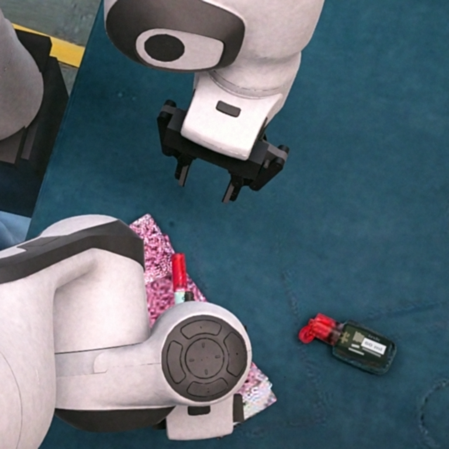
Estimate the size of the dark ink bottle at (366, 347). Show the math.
Real size ~ 7.0 cm
Endpoints: (339, 335), (392, 360)
Size in pixels = sqrt((392 - 339)**2 + (360 - 335)**2) = 59 px
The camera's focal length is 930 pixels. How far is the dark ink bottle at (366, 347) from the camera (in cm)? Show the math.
Depth = focal length * real size / size in pixels = 930 * 7.0 / 59 = 110.3 cm
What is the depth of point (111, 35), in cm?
74.9
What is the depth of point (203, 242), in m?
1.16
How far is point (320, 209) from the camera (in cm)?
118.0
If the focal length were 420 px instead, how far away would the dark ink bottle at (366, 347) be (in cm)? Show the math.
Depth = focal length * real size / size in pixels = 420 * 7.0 / 59 = 49.8 cm
